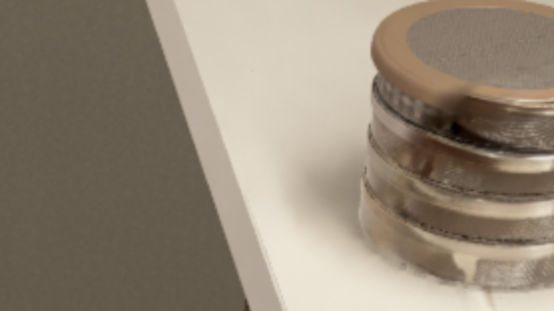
Out of the round stacked container located at x=513, y=208 and the spot at x=136, y=234, closest to the camera is the round stacked container located at x=513, y=208.
Out of the spot at x=252, y=238 and the spot at x=16, y=6, closest to the camera is the spot at x=252, y=238.
Out of the spot at x=279, y=76 and the spot at x=140, y=246, closest to the camera is the spot at x=279, y=76.
Looking through the camera, the spot at x=104, y=246 is about 302 centimeters away.
The distance from the camera to the spot at x=4, y=194 is 299 centimeters.
